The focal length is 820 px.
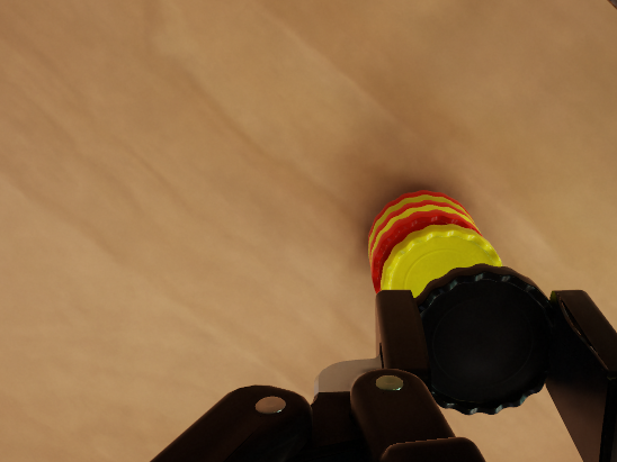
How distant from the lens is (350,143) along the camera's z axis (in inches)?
9.29

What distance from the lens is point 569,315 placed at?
156 mm

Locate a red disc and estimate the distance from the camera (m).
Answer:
(441, 204), 0.226 m

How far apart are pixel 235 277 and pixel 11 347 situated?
0.244 feet

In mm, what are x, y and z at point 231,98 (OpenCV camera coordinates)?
(-22, -37, 232)

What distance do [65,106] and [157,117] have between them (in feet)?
0.084

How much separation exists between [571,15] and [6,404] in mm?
207

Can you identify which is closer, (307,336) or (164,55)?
(164,55)

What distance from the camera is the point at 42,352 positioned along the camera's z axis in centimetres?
25.8

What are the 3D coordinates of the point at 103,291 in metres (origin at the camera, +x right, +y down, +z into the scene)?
(-0.062, 0.018, 0.252)

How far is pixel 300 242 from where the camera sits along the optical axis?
0.808 ft

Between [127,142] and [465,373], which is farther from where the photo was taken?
[127,142]

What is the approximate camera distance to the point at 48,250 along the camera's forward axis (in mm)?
247

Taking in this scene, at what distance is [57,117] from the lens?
234 mm

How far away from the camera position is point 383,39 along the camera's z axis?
0.742 feet

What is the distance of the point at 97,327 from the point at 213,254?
0.044 meters

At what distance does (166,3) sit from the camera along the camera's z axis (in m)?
0.223
